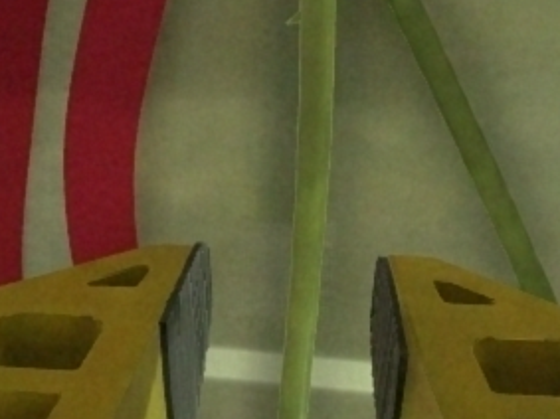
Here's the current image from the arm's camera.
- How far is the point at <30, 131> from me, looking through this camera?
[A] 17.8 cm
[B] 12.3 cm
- [B] 12.3 cm
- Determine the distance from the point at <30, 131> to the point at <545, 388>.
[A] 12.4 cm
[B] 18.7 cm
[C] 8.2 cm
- [C] 8.2 cm
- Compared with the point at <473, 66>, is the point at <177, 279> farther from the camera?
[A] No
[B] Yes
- [A] No
